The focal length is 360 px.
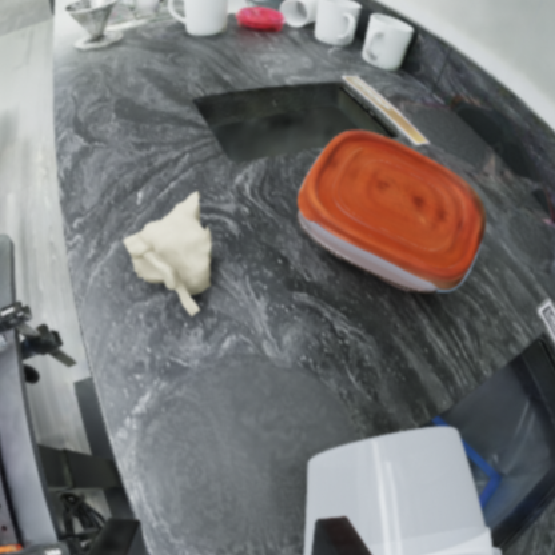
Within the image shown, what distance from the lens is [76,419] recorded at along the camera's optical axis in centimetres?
92.8

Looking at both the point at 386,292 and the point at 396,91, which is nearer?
the point at 386,292

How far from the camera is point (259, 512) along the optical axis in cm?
19.7

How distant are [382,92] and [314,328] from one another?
43.1 centimetres

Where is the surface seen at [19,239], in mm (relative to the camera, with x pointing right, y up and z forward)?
(-1078, 182, 1230)

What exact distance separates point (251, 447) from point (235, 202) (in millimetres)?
215

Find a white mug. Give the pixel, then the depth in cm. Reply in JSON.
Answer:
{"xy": [199, 14], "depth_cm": 50.3}

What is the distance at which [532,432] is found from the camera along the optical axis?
1.291 feet

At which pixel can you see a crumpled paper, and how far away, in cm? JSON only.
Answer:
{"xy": [168, 240], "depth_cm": 25.3}

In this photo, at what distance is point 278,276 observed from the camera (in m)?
0.29

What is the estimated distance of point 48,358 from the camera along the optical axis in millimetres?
1009

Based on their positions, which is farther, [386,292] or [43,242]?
[43,242]

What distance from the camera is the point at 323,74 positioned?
509 millimetres

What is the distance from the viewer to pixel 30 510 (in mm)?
245

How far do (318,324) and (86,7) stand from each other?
0.70m

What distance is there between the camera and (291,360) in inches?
10.11

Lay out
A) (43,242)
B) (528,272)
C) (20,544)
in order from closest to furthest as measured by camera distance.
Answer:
1. (20,544)
2. (528,272)
3. (43,242)

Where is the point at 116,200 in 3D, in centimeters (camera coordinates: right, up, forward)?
(-15.0, 7.5, 31.1)

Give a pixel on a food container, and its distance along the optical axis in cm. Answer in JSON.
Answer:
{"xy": [414, 284], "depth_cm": 25.7}

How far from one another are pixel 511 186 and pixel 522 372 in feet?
0.86
